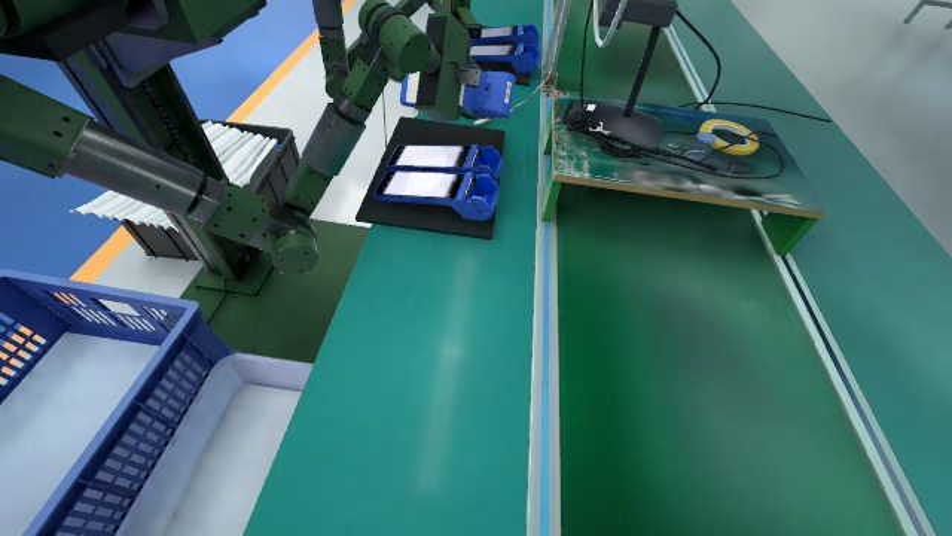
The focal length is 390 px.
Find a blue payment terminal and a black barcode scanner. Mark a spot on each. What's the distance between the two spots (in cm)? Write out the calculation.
Blue payment terminal: pixel (472, 158), depth ≈ 75.7 cm
Black barcode scanner: pixel (613, 119), depth ≈ 75.1 cm
Difference in the image plane ≈ 28.1 cm
Depth difference = 75.7 - 75.1 = 0.6 cm
Total distance = sqrt(difference in the image plane^2 + depth difference^2) = sqrt(28.1^2 + 0.6^2) = 28.1 cm
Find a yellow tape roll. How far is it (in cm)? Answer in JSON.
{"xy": [713, 124], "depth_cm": 80.0}
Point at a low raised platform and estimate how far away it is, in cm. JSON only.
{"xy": [778, 195], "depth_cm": 68.2}
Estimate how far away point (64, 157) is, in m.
0.407
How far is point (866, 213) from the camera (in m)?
0.849
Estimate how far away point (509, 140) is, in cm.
91.3
